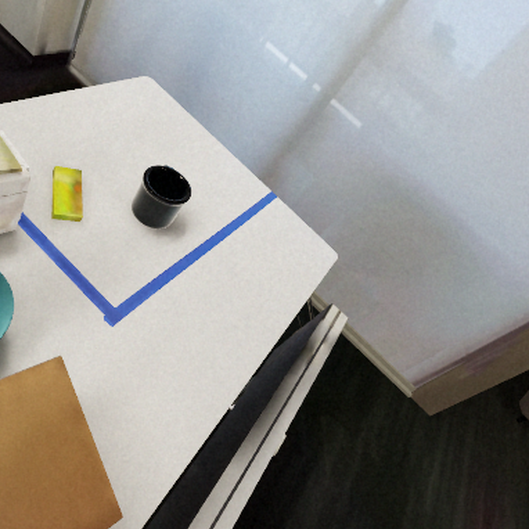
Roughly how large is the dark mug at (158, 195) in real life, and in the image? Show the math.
Real span ≈ 13.0 cm
Endpoints: (139, 221), (177, 171)
Span in pixels = √((177 - 139)² + (221 - 171)²) = 63 px
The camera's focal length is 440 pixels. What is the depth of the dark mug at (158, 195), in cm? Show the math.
Distance from the camera = focal length × real span / span in pixels = 440 × 13.0 / 63 = 90.8 cm
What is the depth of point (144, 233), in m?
0.904
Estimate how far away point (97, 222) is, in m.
0.860
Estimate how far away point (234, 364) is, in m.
0.816
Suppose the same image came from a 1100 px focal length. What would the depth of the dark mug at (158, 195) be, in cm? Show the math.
Distance from the camera = focal length × real span / span in pixels = 1100 × 13.0 / 63 = 227.0 cm
